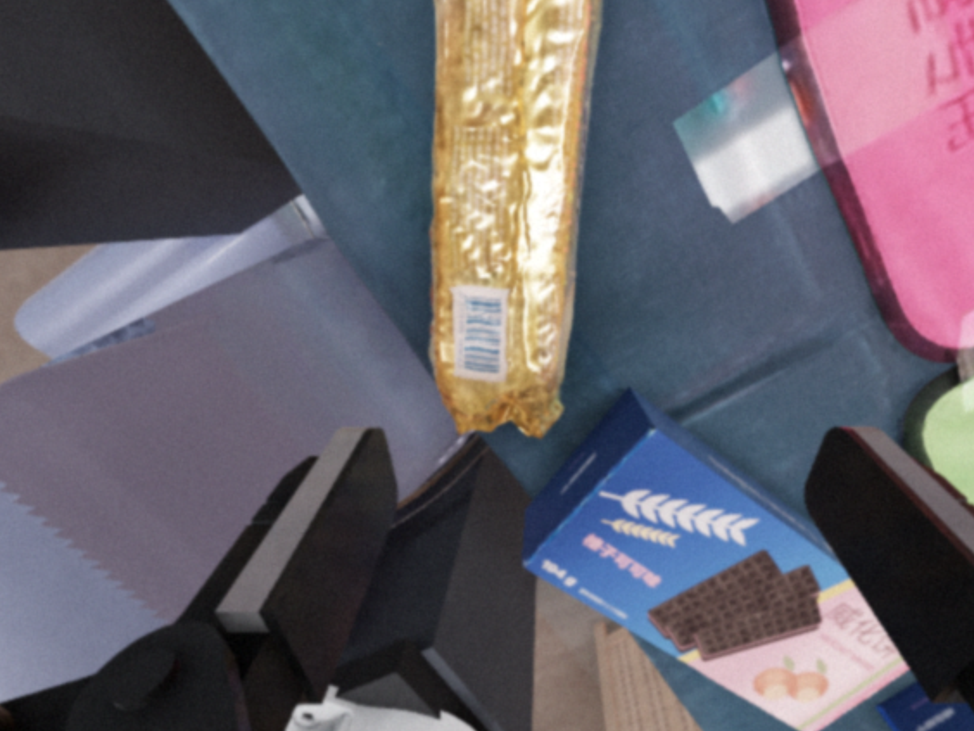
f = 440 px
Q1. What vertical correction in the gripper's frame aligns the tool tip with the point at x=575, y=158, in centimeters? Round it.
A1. 5 cm up.

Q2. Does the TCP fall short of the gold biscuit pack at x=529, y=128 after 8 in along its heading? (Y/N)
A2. N.

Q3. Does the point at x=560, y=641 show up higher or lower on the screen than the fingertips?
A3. Lower.

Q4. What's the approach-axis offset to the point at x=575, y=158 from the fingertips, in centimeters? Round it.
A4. 9 cm.

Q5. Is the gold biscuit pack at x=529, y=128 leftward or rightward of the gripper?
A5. Left.

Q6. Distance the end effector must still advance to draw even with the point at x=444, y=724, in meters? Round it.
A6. 0.06 m.

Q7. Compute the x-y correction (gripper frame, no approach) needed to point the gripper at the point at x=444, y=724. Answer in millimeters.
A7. 79 mm left, 284 mm down.

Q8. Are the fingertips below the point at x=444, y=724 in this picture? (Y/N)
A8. N.

